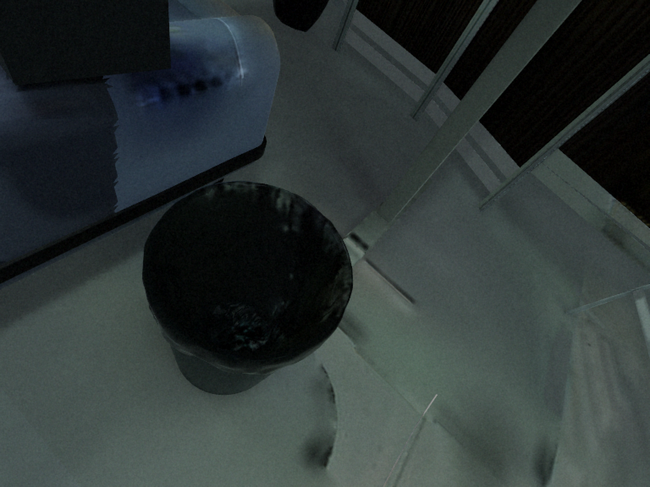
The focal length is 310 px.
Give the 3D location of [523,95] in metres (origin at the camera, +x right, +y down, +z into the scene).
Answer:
(0.629, -0.471, 0.984)

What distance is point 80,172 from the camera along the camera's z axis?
37.8 centimetres

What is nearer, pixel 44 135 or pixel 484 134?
pixel 44 135

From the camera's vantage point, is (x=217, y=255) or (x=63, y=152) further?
(x=217, y=255)

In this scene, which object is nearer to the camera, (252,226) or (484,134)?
(252,226)

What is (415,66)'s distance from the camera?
4.133 feet

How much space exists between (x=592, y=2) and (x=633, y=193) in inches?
20.13

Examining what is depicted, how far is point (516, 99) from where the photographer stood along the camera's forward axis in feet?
3.290

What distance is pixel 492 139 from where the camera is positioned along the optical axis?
1084 mm

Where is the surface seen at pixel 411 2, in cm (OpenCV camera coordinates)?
(32.7, -90.8, 117.1)

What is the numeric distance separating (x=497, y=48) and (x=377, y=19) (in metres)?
0.517

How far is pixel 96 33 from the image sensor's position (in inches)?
11.07

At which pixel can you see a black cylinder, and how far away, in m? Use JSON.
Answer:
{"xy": [236, 326], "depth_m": 0.575}

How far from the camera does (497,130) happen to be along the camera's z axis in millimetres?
1071

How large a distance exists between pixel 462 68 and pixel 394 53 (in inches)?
12.05

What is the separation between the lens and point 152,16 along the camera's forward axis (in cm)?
30.2

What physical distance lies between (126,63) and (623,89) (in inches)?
41.63

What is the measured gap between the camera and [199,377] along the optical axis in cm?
43.0
